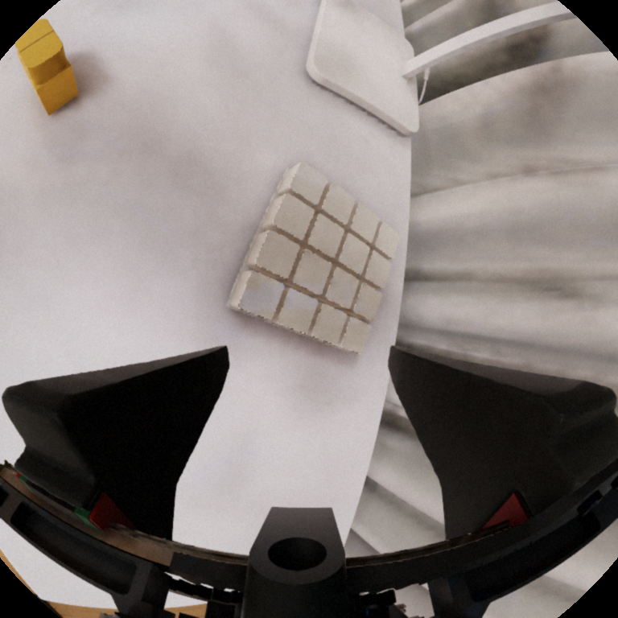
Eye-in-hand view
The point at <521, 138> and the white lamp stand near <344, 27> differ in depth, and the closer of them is the white lamp stand near <344, 27>.
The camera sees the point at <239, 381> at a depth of 21.1 cm.
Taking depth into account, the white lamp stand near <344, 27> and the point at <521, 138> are 26.9 cm apart.
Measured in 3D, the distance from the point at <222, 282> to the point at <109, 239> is 9.2 cm.
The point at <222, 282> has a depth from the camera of 19.7 cm.
